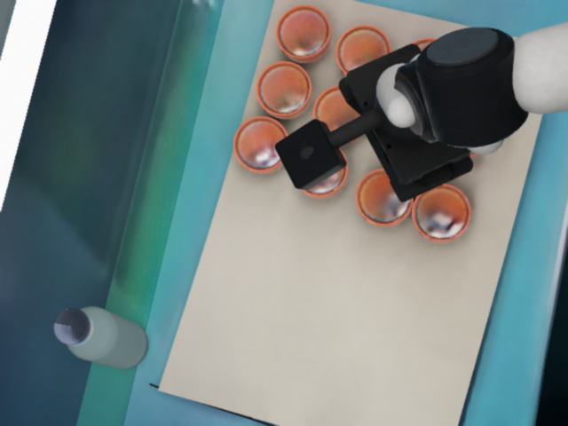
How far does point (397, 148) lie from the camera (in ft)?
2.89

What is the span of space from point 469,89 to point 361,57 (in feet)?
1.44

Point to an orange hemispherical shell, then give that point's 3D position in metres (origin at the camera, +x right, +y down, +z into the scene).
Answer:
(437, 213), at (0.148, 0.000, 1.081)

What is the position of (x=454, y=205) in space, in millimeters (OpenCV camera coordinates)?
(164, -7, 1080)

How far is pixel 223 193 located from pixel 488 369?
0.32 metres

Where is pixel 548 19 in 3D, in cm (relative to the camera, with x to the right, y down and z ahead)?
(26.9, -19.7, 114.6)

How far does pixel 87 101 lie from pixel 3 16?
1.05m

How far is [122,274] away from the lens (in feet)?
3.79

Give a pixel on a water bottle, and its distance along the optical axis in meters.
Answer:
(99, 325), 1.001 meters

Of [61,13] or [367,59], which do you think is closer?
[367,59]

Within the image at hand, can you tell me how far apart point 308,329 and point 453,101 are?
0.45 meters

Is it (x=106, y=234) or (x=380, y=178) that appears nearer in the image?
(x=380, y=178)

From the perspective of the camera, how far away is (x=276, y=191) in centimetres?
114.7

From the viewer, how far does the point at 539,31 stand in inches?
27.89

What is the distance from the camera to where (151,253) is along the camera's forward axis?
1.15 m

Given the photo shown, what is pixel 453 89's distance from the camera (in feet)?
2.29

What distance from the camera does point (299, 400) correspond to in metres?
1.10

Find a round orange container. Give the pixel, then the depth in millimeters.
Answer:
(258, 138), 1124 millimeters

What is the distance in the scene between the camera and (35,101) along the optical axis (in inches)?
47.95
